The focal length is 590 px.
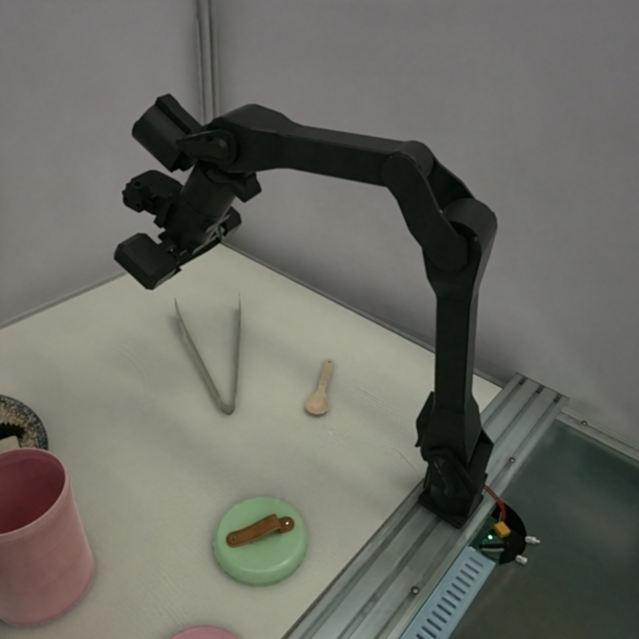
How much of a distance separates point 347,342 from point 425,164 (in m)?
0.524

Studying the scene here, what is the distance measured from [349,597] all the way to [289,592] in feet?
0.223

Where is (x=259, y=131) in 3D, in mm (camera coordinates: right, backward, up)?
(-59, -584, 185)

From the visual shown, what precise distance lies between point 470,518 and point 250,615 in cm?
30.5

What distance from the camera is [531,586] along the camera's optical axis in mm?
689

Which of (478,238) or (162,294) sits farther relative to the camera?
(162,294)

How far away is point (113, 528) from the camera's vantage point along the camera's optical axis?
71.5 centimetres

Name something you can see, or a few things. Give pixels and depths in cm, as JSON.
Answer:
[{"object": "green round lid", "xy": [254, 524], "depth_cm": 69.6}, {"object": "small wooden spoon", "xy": [312, 402], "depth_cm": 90.5}]

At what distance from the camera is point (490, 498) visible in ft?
2.573

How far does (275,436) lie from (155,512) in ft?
0.639

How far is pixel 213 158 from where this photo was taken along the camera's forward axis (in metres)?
0.613

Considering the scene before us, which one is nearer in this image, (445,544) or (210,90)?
(445,544)

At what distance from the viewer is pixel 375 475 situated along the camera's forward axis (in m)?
0.804

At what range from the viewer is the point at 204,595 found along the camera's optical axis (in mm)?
655

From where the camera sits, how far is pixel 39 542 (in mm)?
555

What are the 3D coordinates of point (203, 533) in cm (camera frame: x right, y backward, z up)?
(-14.0, -71.8, -25.9)

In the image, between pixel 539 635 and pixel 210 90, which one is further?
pixel 210 90

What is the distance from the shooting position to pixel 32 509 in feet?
2.170
